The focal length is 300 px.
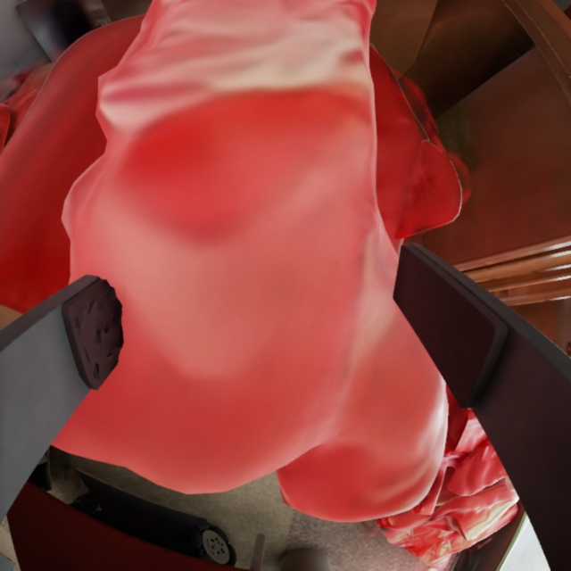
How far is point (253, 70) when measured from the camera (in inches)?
2.41

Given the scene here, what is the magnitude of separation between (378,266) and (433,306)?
0.102 ft

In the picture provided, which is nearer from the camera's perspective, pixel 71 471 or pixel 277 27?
pixel 277 27

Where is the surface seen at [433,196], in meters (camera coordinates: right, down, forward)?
(0.093, -0.056, 0.166)

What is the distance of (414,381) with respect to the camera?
96 mm

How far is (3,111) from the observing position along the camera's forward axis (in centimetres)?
23.8

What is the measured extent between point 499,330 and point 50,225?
0.226 meters

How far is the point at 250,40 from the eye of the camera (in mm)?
69

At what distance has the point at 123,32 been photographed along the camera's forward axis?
0.198 metres

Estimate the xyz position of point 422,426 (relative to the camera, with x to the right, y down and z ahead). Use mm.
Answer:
(50, 51, 92)

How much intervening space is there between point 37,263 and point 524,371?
0.239m

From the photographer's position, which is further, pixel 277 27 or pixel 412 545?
pixel 412 545

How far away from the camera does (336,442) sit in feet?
0.316

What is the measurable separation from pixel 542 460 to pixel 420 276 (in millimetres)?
56

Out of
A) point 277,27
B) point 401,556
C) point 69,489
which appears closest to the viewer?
point 277,27

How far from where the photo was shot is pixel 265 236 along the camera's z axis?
0.204ft

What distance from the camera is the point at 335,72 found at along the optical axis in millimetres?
67
